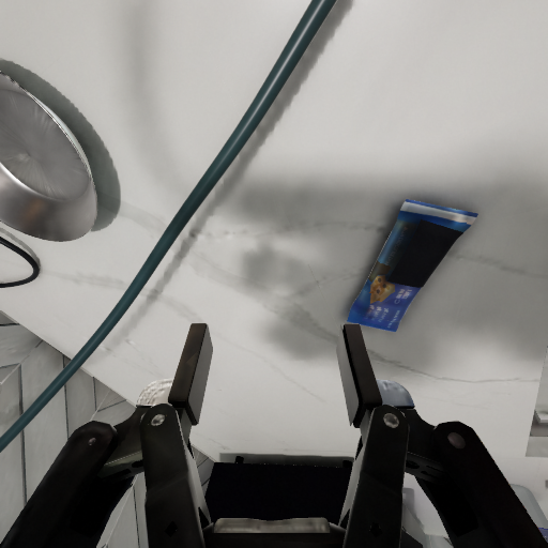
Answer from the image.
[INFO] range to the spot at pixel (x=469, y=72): 14.8cm
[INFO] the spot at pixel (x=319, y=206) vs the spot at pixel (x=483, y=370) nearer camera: the spot at pixel (x=319, y=206)
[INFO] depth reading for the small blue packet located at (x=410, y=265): 21.7cm
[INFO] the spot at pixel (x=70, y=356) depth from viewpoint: 46.7cm
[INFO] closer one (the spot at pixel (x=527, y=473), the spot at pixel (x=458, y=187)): the spot at pixel (x=458, y=187)
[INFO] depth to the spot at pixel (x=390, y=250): 21.2cm
